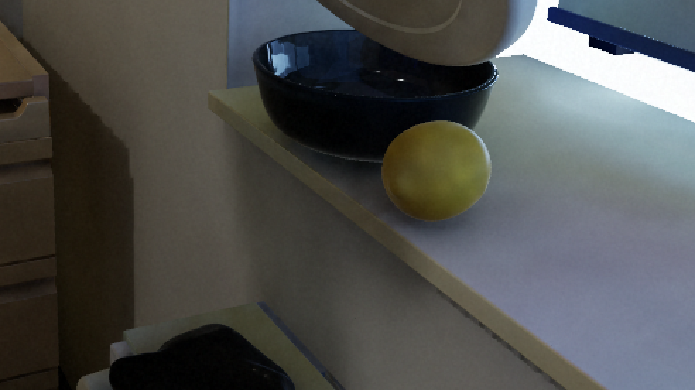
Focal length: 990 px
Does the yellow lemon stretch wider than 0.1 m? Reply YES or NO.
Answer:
NO
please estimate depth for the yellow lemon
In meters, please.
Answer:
0.621 m
